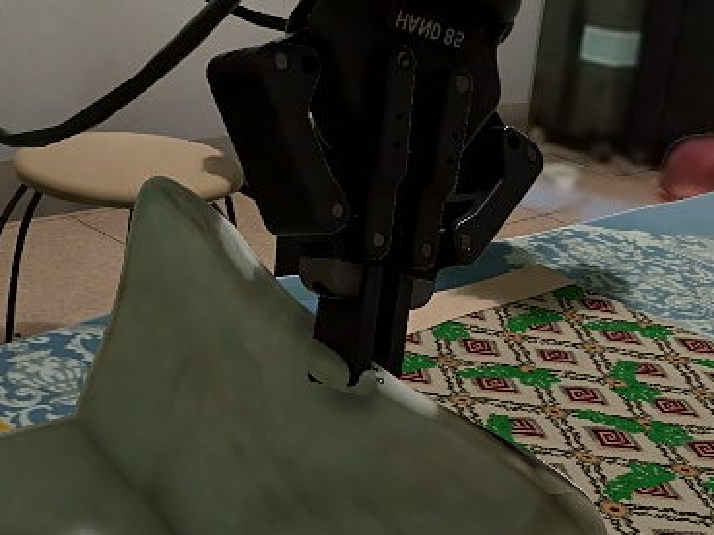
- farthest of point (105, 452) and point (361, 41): Point (105, 452).
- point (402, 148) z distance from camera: 36.7 cm.
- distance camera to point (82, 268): 229.6 cm.
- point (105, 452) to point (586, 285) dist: 77.0 cm.
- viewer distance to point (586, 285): 120.9 cm.
